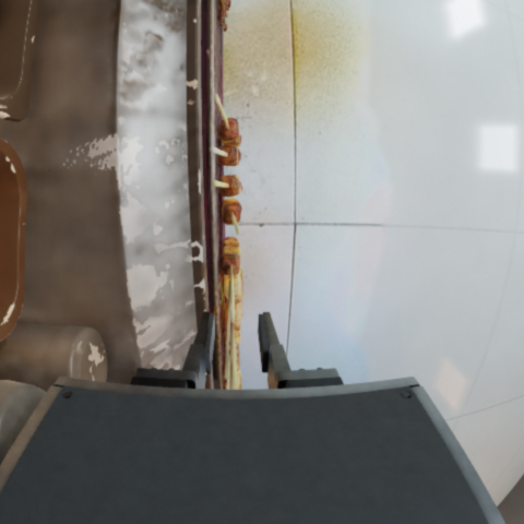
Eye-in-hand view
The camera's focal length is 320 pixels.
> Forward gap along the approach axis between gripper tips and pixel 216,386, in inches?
10.7 in
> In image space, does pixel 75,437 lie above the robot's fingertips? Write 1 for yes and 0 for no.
0
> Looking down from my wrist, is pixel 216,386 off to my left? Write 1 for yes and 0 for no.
1
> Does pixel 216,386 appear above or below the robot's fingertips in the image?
below
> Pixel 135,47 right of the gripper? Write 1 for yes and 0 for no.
0
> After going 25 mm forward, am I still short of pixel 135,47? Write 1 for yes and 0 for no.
1
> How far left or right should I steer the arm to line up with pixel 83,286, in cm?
left by 12.1 cm
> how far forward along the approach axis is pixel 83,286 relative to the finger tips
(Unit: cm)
3.4 cm
